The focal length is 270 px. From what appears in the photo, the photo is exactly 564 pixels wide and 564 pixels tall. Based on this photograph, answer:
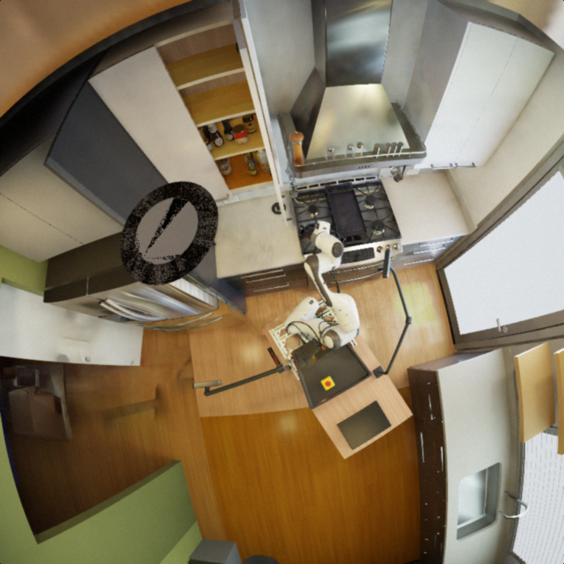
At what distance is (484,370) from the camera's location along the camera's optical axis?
63.23 inches

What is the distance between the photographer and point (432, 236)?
1939mm

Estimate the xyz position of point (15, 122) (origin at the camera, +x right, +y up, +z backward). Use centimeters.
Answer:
(-134.3, 80.3, -73.3)

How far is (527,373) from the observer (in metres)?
1.10

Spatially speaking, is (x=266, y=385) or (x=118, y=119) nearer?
(x=118, y=119)

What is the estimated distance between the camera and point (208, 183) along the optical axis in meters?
1.47

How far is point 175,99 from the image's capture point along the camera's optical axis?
882mm

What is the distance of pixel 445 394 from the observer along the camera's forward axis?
1.61 metres

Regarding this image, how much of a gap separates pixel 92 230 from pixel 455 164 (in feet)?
7.34

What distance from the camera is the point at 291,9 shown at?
2.548 feet

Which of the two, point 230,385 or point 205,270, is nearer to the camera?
point 230,385

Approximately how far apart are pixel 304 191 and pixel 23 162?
1.92 meters

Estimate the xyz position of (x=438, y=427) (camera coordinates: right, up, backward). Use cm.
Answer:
(122.9, -114.2, -171.1)

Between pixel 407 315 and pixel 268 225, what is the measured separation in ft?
4.03

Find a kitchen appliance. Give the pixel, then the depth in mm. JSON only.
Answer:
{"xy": [114, 291], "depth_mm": 1234}

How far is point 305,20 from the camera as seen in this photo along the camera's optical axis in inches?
33.00

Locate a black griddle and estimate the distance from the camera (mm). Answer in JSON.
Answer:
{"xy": [348, 218], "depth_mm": 1988}

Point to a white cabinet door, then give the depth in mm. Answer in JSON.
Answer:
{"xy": [176, 140], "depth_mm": 1103}

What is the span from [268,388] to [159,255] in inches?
101.63

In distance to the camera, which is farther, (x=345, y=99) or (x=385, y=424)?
(x=385, y=424)
